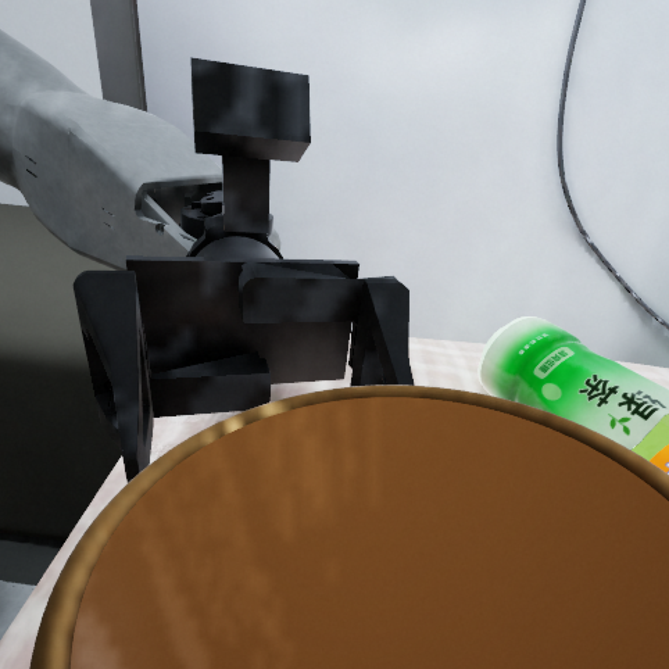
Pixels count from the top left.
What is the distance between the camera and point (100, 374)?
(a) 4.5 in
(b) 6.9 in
b
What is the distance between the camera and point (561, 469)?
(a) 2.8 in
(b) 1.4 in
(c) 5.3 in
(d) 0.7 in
a
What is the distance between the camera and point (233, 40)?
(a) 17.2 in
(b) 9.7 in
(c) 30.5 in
a
